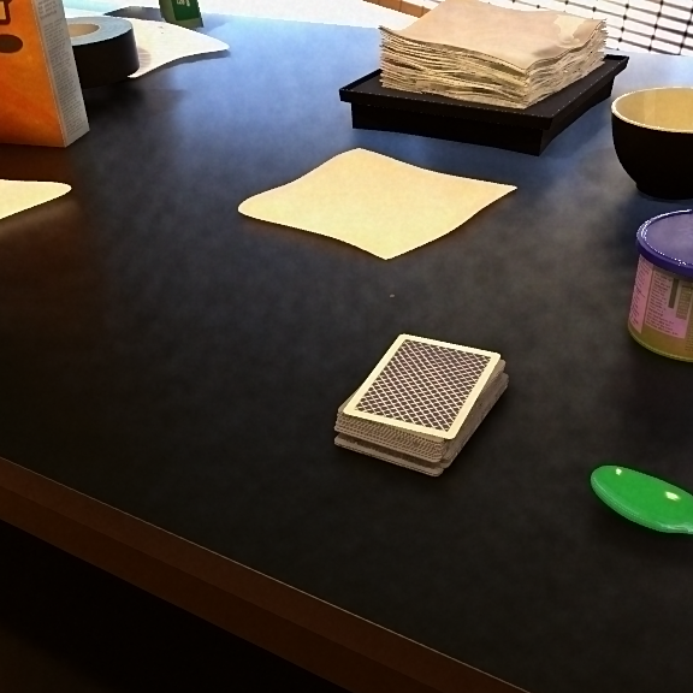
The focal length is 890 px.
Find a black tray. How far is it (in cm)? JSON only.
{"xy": [535, 131], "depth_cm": 81.1}
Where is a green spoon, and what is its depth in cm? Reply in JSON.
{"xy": [621, 495], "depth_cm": 43.9}
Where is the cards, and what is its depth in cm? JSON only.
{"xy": [398, 389], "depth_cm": 49.9}
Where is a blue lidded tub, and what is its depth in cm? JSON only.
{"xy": [663, 296], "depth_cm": 52.5}
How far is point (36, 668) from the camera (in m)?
0.76
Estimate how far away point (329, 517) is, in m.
0.44
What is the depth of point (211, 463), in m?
0.48
